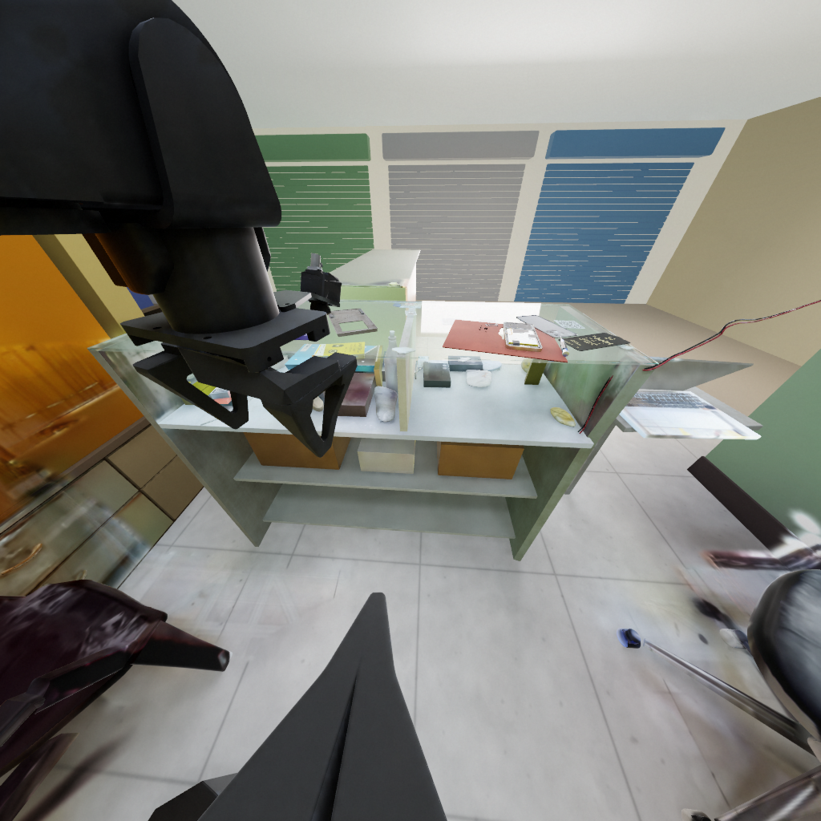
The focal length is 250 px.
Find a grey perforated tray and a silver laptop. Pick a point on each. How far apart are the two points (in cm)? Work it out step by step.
Grey perforated tray: at (357, 313), depth ≈ 75.2 cm
Silver laptop: at (673, 410), depth ≈ 81.5 cm
Difference in the image plane ≈ 106.4 cm
Depth difference = 81.5 − 75.2 = 6.3 cm
Distance = √(difference in the image plane² + depth difference²) = √(106.4² + 6.3²) = 106.6 cm
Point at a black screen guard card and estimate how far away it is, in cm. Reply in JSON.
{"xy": [579, 344], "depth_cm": 58.6}
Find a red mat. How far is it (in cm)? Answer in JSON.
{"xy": [459, 336], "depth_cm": 62.3}
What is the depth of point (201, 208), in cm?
10.0
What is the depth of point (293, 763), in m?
0.04
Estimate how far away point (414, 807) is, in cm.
3.3
